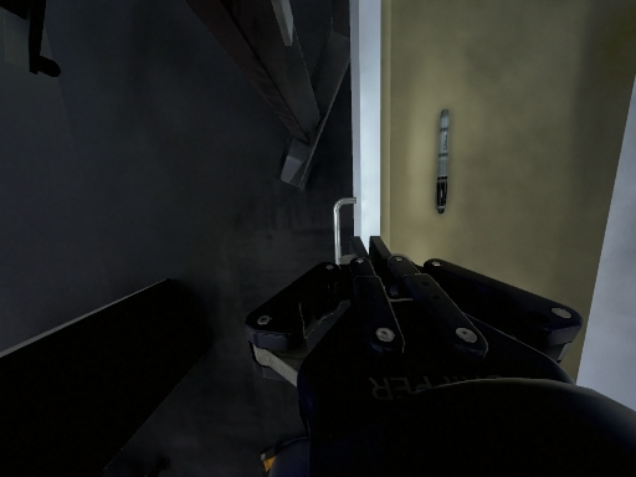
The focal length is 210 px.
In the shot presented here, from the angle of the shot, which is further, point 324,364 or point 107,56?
point 107,56

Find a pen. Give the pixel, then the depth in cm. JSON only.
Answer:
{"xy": [444, 172], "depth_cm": 29.2}

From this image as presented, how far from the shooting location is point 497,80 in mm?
276

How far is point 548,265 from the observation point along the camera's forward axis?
1.025 ft

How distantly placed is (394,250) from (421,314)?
25.6 centimetres

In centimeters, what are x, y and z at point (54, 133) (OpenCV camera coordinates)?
(-117.9, -46.9, 95.9)

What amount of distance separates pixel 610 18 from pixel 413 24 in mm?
225

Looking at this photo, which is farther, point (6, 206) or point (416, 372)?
point (6, 206)

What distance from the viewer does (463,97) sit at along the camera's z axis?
0.284 m

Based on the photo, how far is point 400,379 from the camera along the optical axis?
6.3 centimetres

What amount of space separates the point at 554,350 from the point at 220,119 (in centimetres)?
106.8

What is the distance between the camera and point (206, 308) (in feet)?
3.437

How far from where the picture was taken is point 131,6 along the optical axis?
2.718ft

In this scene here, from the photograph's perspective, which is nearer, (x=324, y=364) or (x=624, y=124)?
(x=324, y=364)

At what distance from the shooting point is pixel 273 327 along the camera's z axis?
0.080 meters

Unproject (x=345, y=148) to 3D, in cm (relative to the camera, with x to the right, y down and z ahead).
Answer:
(11.0, -35.4, 84.5)

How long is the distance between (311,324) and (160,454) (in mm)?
1925

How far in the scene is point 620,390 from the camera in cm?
18.4
